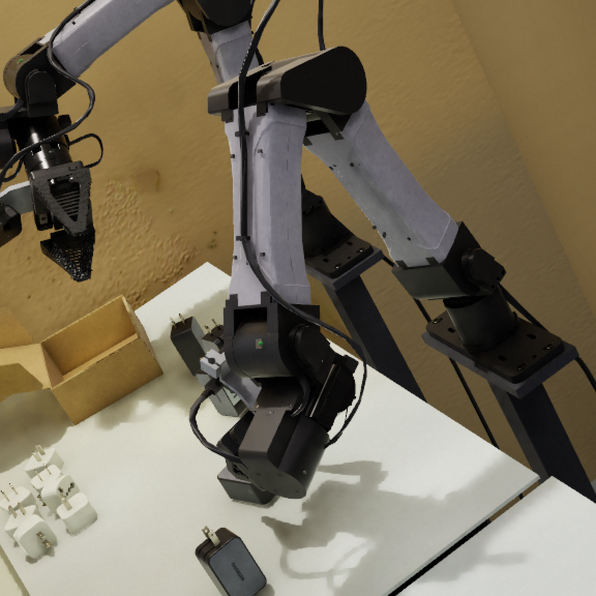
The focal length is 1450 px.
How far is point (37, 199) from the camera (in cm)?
169.8
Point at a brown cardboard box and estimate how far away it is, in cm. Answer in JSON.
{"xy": [115, 361], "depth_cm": 186.3}
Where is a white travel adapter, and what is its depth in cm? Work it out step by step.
Pixel: (41, 535)
Edges: (23, 521), (46, 550)
Apparent size = √((46 - 23)² + (550 - 521)²) = 37 px
Actual size ≈ 4.2 cm
Distance from the camera = focal length × actual size / apparent size = 1450 × 4.2 / 37 = 164.6 cm
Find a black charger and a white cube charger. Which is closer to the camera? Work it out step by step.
Black charger: pixel (238, 566), depth ≈ 137.7 cm
White cube charger: pixel (82, 516), depth ≈ 164.4 cm
Depths: 137.7 < 164.4
Answer: black charger
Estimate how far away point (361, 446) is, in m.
1.529
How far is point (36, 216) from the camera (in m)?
1.758
